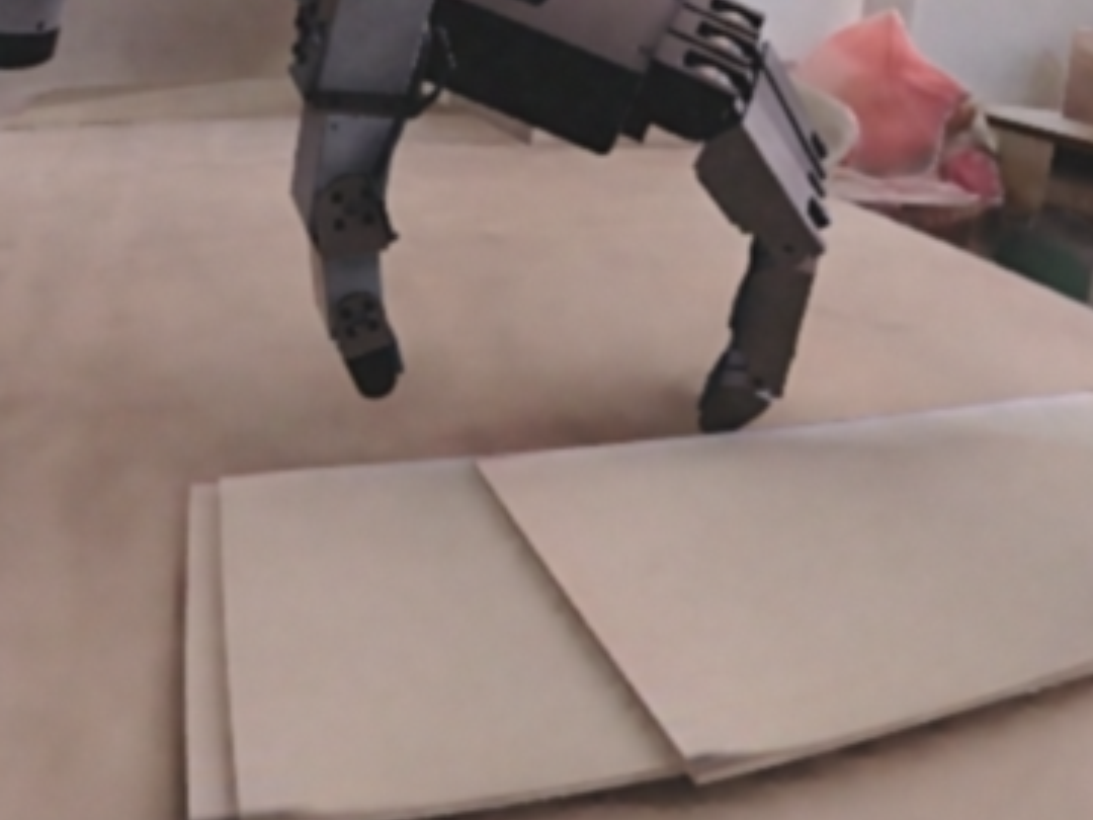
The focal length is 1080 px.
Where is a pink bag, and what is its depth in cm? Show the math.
Pixel: (894, 104)
Edges: (826, 38), (937, 160)
Apparent span = sqrt((937 - 826)^2 + (160 - 38)^2) = 165 px
Actual span: about 30.8 cm
Depth = focal length * actual span / apparent span = 1080 * 30.8 / 165 = 201.6 cm
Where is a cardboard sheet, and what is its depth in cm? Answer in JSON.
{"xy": [778, 590], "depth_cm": 30.9}
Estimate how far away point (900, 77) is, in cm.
184.9
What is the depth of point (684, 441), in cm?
40.7
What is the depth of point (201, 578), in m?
0.299
